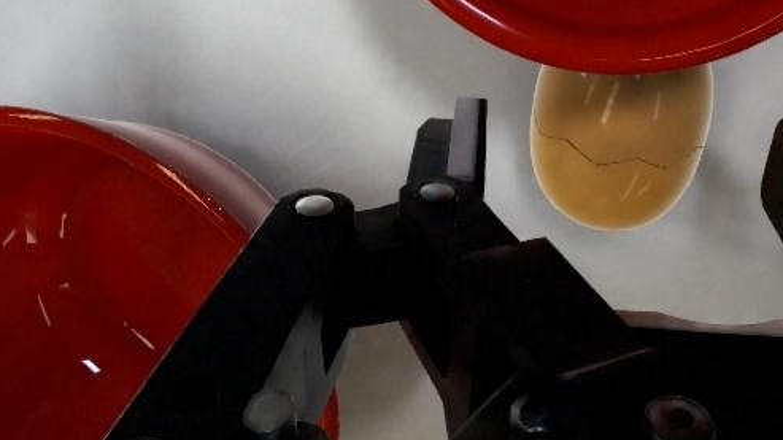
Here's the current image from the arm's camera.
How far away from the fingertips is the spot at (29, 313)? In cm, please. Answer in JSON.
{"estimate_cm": 23.3}

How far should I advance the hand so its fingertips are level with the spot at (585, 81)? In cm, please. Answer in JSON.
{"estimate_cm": 0.9}

